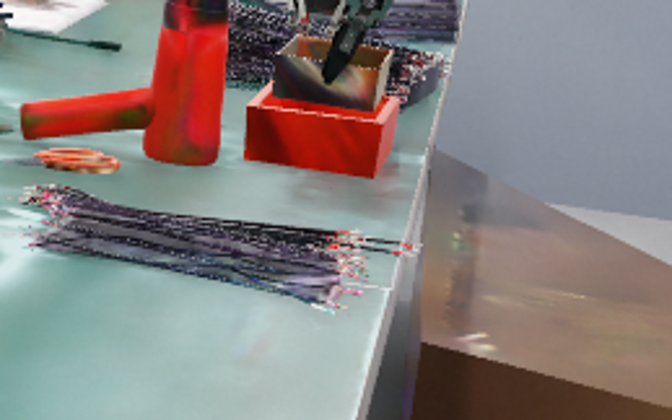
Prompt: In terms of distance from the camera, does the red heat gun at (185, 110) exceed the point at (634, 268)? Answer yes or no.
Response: No

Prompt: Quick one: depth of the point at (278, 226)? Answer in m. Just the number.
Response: 2.17

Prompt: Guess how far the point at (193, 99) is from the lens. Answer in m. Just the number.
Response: 2.43

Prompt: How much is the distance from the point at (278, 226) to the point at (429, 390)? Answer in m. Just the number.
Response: 1.46

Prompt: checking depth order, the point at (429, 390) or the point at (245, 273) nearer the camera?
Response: point at (245, 273)

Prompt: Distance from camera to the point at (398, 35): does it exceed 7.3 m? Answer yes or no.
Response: No

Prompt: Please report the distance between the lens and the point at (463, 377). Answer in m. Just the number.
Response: 3.58

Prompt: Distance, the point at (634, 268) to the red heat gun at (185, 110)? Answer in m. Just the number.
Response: 1.97

